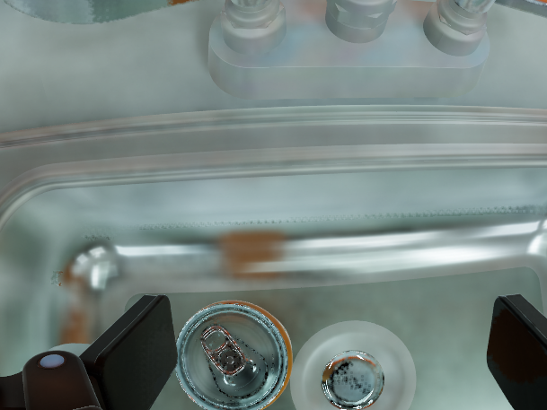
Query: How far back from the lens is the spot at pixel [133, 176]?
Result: 8 in
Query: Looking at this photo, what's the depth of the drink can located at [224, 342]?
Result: 7 in
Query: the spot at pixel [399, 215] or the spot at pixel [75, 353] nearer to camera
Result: the spot at pixel [75, 353]
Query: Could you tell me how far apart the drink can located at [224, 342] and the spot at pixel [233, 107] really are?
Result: 5 in
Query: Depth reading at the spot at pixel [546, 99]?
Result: 8 in
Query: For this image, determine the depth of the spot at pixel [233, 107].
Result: 8 in
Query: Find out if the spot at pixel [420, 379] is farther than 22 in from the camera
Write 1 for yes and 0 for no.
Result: 0
